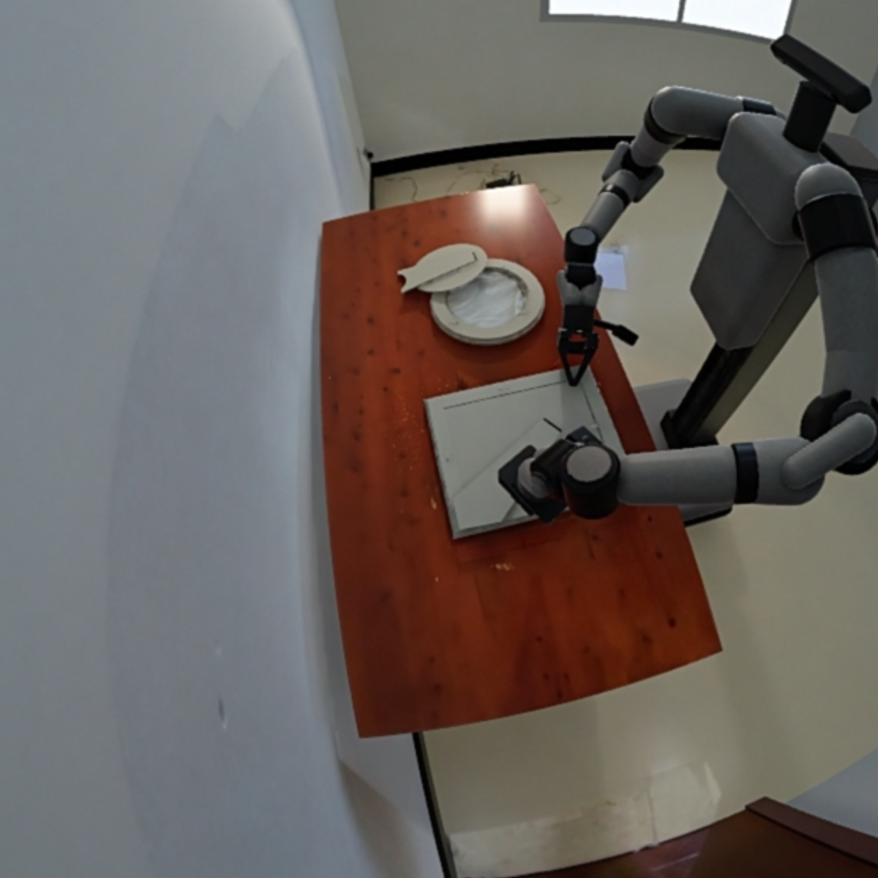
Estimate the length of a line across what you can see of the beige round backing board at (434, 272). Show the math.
Physical size ≈ 18.4 cm
Edges: (406, 282), (485, 256)
Apparent size = √((485 - 406)² + (282 - 256)²) = 83 px
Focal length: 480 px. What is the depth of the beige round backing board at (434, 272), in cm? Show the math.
Distance = focal length × physical size / apparent size = 480 × 18.4 / 83 = 106.4 cm
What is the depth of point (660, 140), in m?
0.692
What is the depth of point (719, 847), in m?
0.836
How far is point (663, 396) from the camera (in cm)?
148.4
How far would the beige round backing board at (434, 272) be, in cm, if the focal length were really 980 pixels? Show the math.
Distance = focal length × physical size / apparent size = 980 × 18.4 / 83 = 217.3 cm
